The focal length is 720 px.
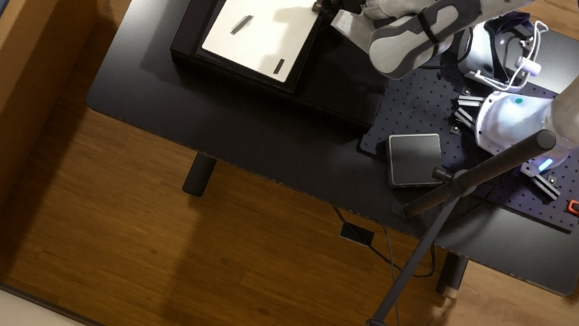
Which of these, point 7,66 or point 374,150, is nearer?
point 374,150

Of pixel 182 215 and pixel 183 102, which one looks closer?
pixel 183 102

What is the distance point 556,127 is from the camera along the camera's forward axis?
1.31 m

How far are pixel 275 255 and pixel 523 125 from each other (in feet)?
3.39

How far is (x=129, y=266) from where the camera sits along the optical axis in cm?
230.1

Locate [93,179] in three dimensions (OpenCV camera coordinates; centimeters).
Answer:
(-63.6, 5.4, 234.9)

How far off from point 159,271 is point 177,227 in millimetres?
151

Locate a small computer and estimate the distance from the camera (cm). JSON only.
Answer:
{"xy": [413, 168], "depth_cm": 162.0}

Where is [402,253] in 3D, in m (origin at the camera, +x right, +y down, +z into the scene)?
(0.371, 0.298, 2.378)

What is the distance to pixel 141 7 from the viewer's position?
1.70 m

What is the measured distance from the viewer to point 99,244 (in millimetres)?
2308

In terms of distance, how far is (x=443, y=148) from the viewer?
65.94 inches

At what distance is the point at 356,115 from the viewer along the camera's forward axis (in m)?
1.60

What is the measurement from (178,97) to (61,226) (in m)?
0.87

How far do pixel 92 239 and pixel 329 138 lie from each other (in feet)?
3.31

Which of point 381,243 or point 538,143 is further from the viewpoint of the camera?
point 381,243

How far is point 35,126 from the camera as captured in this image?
7.552ft

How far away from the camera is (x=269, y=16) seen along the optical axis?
1.58 meters
